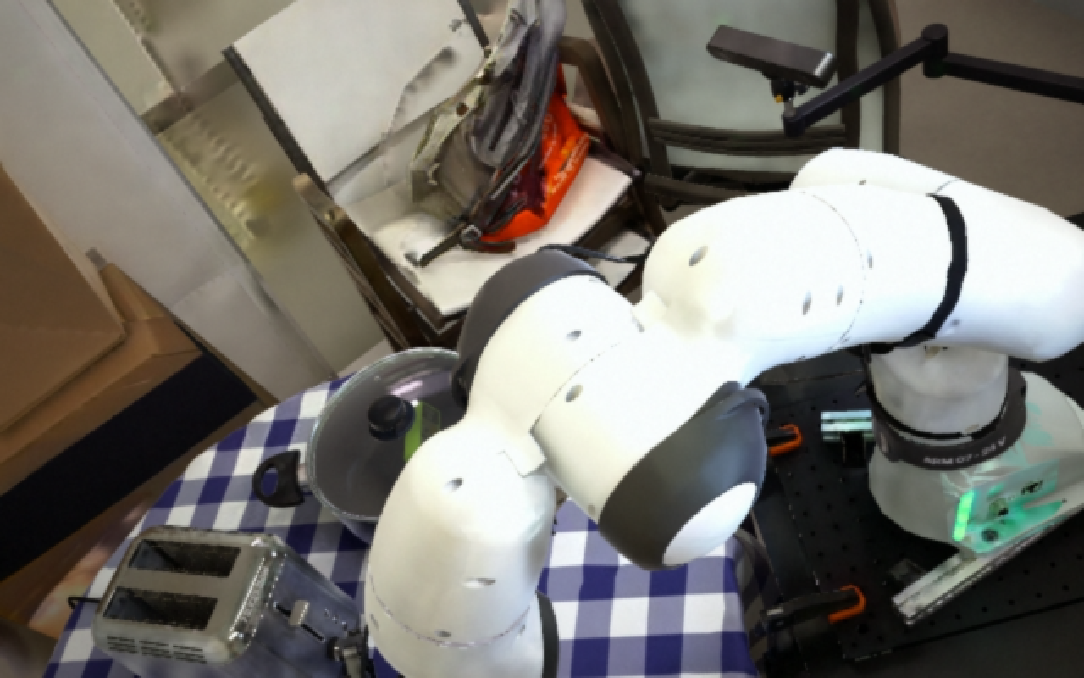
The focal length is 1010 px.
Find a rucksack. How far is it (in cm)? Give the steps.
Pixel: (439, 173)
Edges: (430, 118), (536, 144)
Apparent span = √((536 - 430)² + (144 - 118)²) = 109 px
Actual span ≈ 19.3 cm
Depth = focal length × actual span / apparent span = 1010 × 19.3 / 109 = 178.8 cm
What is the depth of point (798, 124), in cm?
123.5
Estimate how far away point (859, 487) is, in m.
1.082
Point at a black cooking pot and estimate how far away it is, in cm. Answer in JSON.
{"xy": [287, 478], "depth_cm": 122.4}
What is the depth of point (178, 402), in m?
1.606
